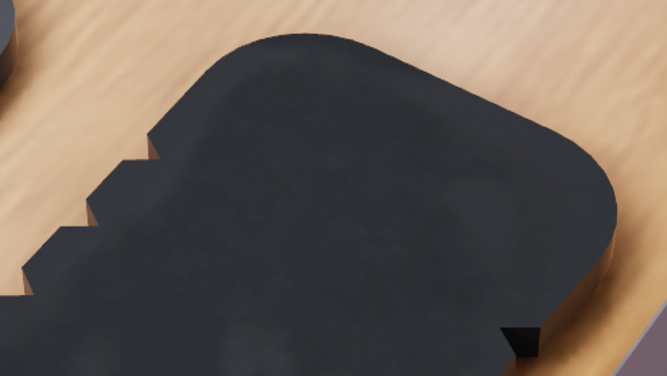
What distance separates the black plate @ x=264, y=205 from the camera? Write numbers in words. Three hundred eleven millimetres
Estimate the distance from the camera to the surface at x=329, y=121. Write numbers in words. Three hundred twenty millimetres
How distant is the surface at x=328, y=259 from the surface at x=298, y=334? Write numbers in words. Eleven millimetres
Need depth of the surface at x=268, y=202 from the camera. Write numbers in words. Three hundred eleven millimetres
